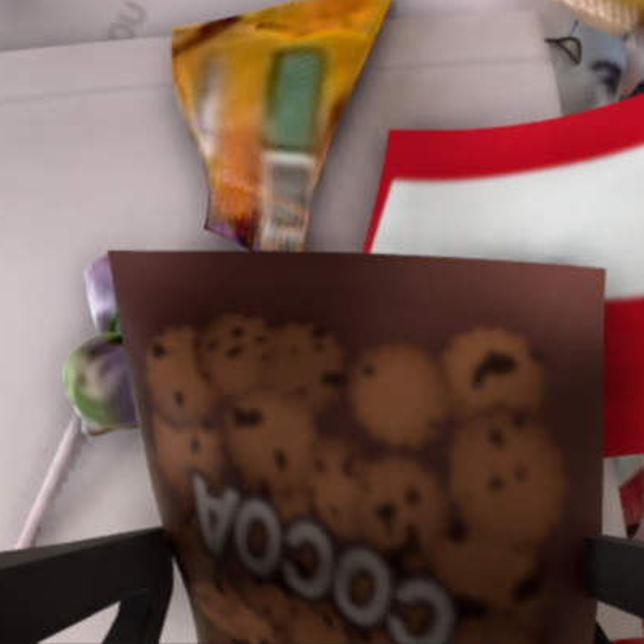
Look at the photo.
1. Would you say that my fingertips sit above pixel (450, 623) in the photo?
Yes.
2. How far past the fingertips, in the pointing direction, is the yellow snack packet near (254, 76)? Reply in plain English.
Counting only the direction the gripper points, the yellow snack packet near (254, 76) is ahead of the jaw tips by 5.5 cm.
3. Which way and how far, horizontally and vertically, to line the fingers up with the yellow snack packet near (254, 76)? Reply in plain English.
To face the yellow snack packet near (254, 76) head-on, the hand should translate 2.5 cm to the left and 11.2 cm up.
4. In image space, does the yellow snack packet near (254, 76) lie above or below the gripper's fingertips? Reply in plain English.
In the image, the yellow snack packet near (254, 76) is above the gripper's fingertips.
